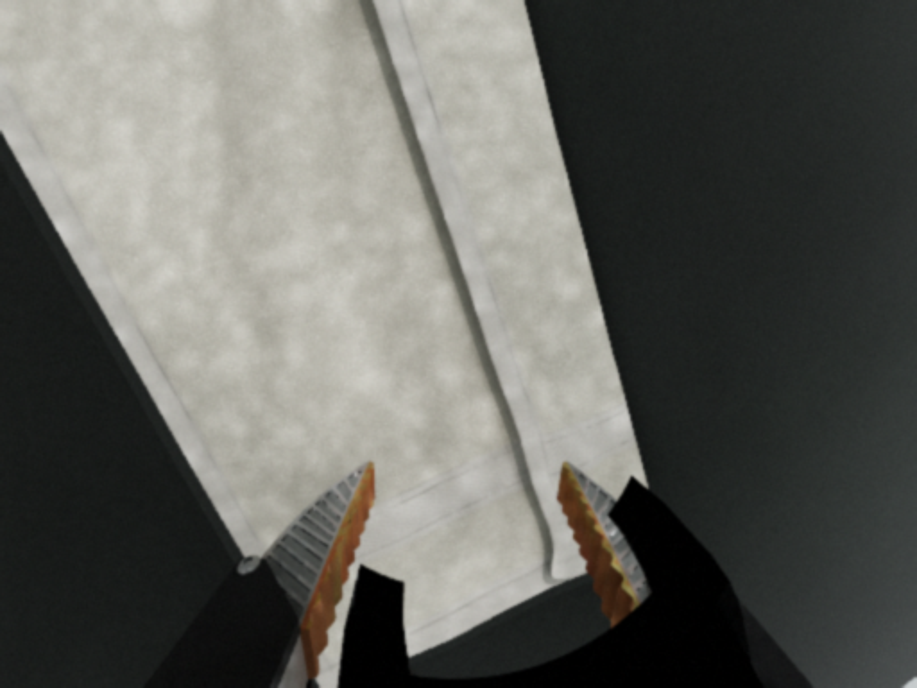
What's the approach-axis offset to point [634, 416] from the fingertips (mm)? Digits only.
71
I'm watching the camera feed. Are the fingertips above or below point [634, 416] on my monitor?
Below
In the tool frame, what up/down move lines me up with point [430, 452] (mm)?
down: 16
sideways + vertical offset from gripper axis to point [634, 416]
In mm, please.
right: 96; down: 11
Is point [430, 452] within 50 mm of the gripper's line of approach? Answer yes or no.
Yes
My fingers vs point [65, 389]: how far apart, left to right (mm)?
left: 164
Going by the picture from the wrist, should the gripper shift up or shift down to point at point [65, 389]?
up
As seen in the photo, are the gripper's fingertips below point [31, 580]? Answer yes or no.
No
